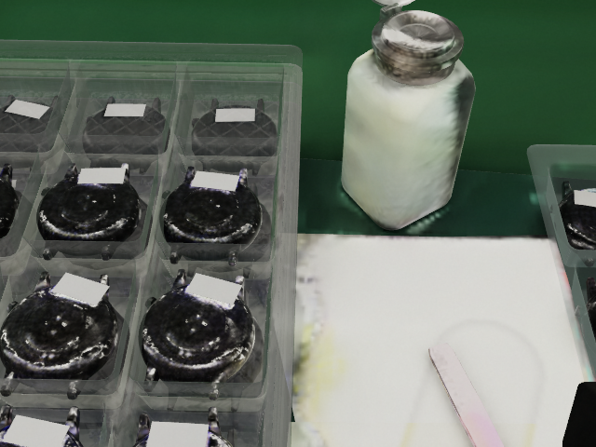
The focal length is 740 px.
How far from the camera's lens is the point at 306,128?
438 millimetres

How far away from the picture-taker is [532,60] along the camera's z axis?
48.1 cm

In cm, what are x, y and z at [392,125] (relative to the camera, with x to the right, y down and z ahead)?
(4.2, -4.3, 32.8)

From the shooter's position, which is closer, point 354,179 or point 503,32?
point 354,179

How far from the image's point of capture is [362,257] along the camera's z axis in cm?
36.9

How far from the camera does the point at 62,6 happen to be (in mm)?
520

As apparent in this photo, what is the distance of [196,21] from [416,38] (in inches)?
8.92

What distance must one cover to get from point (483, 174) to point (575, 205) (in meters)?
0.053

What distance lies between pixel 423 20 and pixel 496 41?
18.4 centimetres

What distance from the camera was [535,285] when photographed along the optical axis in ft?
1.174

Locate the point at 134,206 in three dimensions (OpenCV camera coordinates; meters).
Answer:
(-0.072, -0.008, 0.328)

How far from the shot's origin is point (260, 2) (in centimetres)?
52.3

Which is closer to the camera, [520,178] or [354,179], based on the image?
[354,179]

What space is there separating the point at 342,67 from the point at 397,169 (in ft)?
0.495

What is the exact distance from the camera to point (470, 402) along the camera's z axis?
1.030ft

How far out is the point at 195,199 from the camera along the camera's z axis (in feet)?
1.075

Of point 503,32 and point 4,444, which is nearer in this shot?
point 4,444
